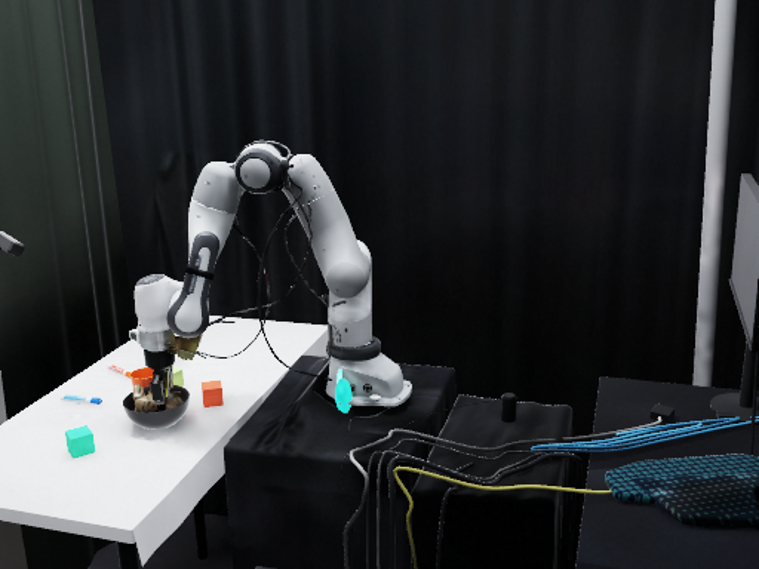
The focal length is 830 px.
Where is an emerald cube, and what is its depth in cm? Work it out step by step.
Location: (82, 442)
Endpoints: (76, 428), (83, 456)
Span in pixels = sqrt((83 - 76)**2 + (456 - 428)**2) = 29 px
True span ~ 6.9 cm
Depth = focal length * true span / span in pixels = 830 * 6.9 / 29 = 197.5 cm
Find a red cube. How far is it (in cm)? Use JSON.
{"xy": [214, 387], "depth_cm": 224.1}
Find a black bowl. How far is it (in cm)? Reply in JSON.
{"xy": [148, 418], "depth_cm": 208.1}
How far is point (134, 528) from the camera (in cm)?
172.0
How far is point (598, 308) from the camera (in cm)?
271.3
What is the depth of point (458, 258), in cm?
283.0
